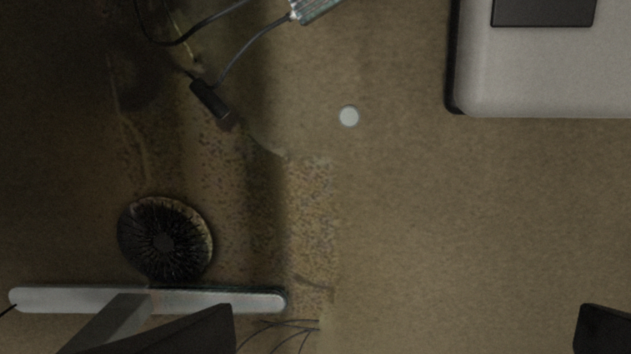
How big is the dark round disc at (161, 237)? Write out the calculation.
Real size ≈ 21.8 cm
Edges: (122, 211), (206, 267)
Apparent size = √((206 − 122)² + (267 − 211)²) = 101 px
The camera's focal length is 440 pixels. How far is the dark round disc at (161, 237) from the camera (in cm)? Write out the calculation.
Distance = focal length × real size / apparent size = 440 × 21.8 / 101 = 95.0 cm
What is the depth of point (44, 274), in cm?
107.2
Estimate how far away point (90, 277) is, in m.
1.071
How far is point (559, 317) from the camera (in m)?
1.073
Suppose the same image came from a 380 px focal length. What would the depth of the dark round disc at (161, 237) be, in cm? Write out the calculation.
Distance = focal length × real size / apparent size = 380 × 21.8 / 101 = 82.0 cm
